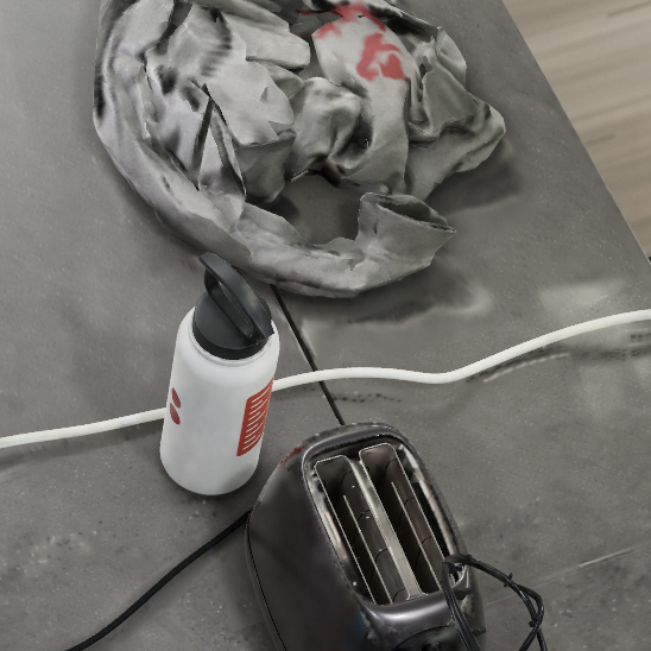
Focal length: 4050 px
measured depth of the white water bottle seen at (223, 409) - 3.57 metres
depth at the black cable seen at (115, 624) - 3.60 metres
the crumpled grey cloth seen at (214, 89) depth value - 3.82 metres
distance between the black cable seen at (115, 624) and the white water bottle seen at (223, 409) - 0.22 metres
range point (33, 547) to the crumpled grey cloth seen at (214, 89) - 0.48 metres
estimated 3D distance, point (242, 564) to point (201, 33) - 0.53 metres
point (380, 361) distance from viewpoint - 3.81 metres
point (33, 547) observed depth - 3.65 metres
